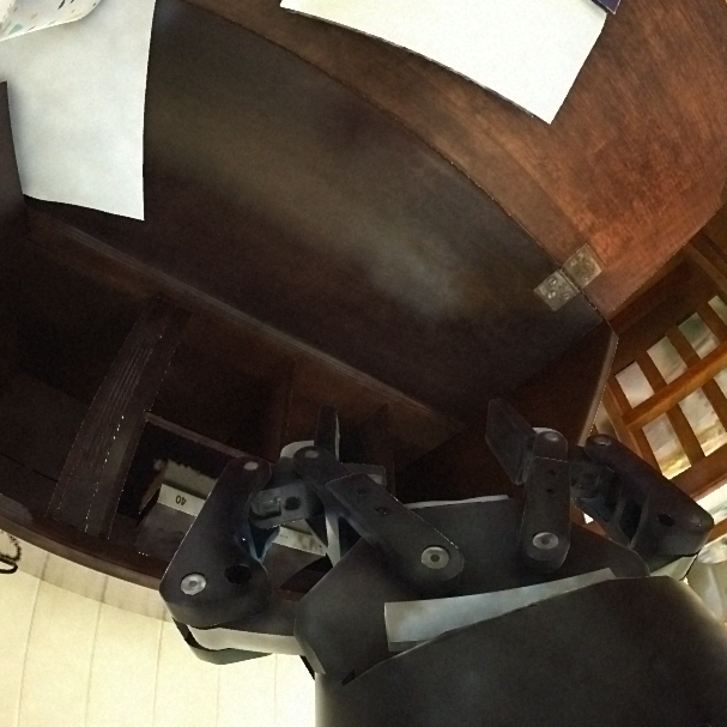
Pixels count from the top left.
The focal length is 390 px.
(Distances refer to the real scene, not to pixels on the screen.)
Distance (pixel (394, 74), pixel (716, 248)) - 83 centimeters
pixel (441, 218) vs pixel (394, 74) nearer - pixel (394, 74)
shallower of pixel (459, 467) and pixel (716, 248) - pixel (459, 467)
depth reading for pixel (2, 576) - 27 centimeters
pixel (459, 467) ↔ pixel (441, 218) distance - 31 centimeters
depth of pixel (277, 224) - 30 centimeters
